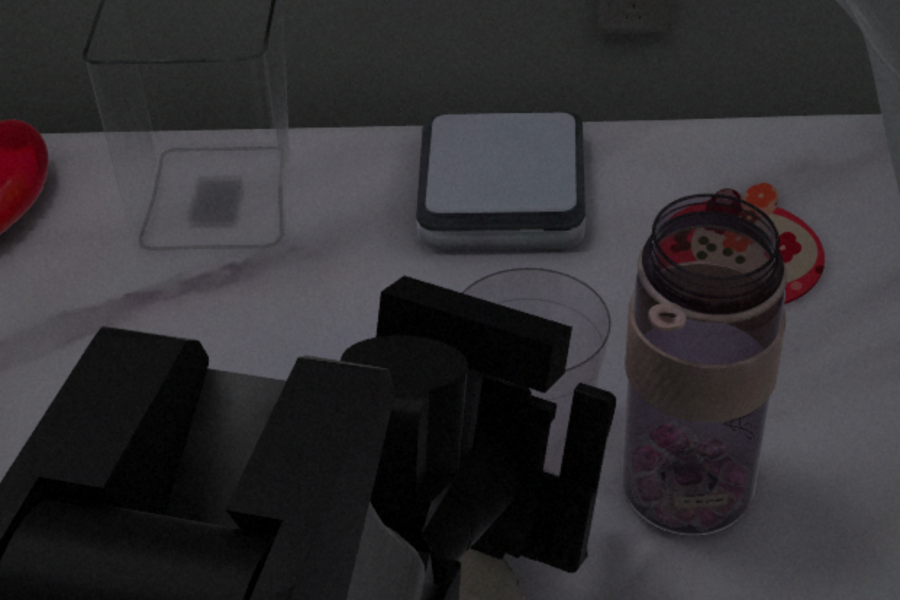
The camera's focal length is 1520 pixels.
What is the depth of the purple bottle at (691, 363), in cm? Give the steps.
True span ~ 8.0 cm
Edge pixels: (624, 359), (778, 369)
Apparent span = sqrt((778 - 624)**2 + (369 - 359)**2) = 154 px
Distance = focal length * true span / apparent span = 1520 * 8.0 / 154 = 79.0 cm
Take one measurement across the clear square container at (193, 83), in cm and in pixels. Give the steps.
True span ~ 13.6 cm
Edge pixels: (98, 108), (286, 102)
Apparent span = sqrt((286 - 98)**2 + (108 - 102)**2) = 188 px
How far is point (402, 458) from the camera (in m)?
0.65
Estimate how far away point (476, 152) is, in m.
1.12
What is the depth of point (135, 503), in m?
0.43
